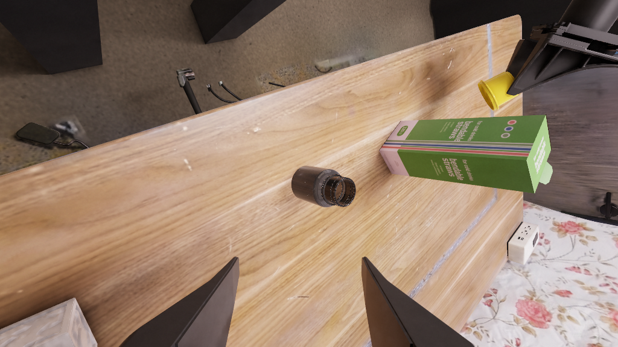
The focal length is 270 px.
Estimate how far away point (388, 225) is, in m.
0.487
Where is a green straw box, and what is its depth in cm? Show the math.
Pixel: (454, 143)
Edges: (464, 118), (466, 184)
Apparent size = sqrt((466 - 464)^2 + (184 - 118)^2) = 66 px
Physical size: about 9.4 cm
Distance from the camera = focal length * physical size / apparent size = 270 * 9.4 / 66 = 38.5 cm
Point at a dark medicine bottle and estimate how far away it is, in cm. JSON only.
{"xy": [311, 182], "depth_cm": 31.2}
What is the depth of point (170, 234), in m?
0.271
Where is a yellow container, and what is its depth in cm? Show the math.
Pixel: (494, 93)
Edges: (494, 76), (503, 103)
Apparent size = sqrt((503 - 494)^2 + (103 - 76)^2) = 28 px
Physical size: about 4.5 cm
Distance from the camera = focal length * physical size / apparent size = 270 * 4.5 / 28 = 43.4 cm
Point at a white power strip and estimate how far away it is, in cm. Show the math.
Pixel: (530, 232)
Edges: (511, 235), (534, 248)
Apparent size = sqrt((534 - 511)^2 + (248 - 235)^2) = 26 px
Physical size: about 8.8 cm
Distance from the camera = focal length * physical size / apparent size = 270 * 8.8 / 26 = 91.4 cm
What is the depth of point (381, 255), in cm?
48.4
